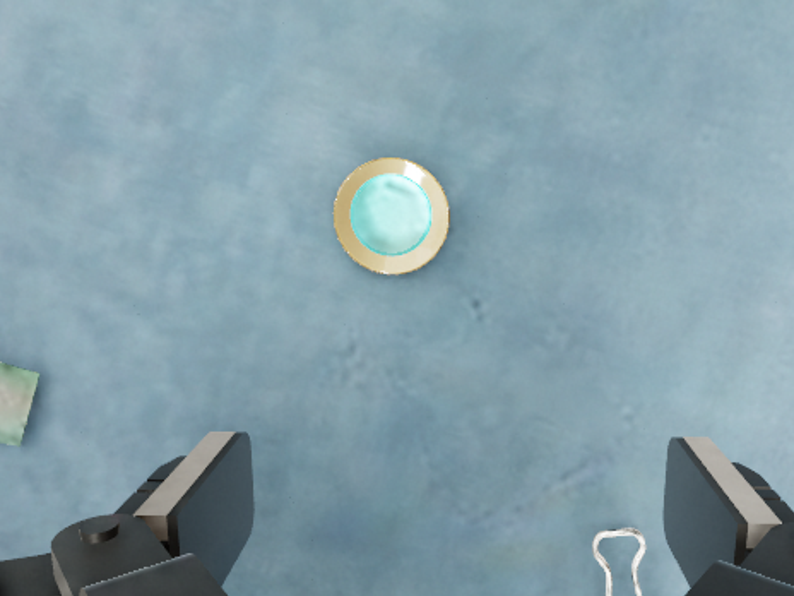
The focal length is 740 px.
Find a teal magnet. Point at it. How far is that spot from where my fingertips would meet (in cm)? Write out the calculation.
Where the fingertips would meet: pixel (458, 469), depth: about 15.2 cm
Teal magnet: pixel (389, 216), depth: about 18.6 cm
Ahead = object depth - fingertip depth = 18.6 - 15.2 = 3.4 cm
Right of the fingertips: about -1.7 cm
Down from the fingertips: about -5.6 cm
Straight-line distance = sqrt(ahead^2 + right^2 + down^2) = sqrt(3.4^2 + (-1.7)^2 + (-5.6)^2) = 6.8 cm
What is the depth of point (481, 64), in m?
0.19
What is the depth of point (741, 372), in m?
0.21
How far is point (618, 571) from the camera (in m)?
0.22
